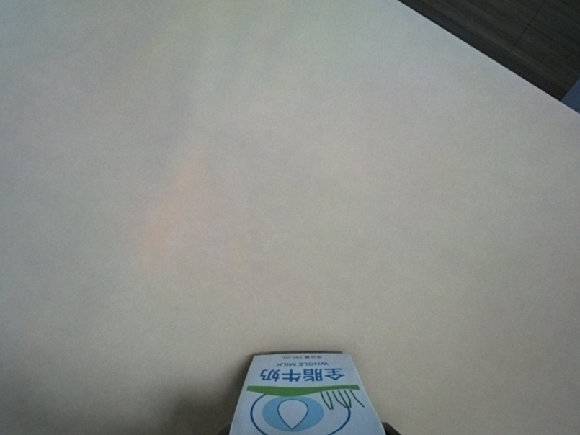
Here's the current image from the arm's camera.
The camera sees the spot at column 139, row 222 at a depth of 9.4 inches.
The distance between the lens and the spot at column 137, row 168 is 9.4 inches.
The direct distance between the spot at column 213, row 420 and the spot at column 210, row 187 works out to 6.3 inches.
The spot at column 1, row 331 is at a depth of 9.6 inches.
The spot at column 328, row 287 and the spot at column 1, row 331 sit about 9.2 inches from each other.
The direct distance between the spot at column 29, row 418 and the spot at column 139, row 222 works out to 6.3 inches.
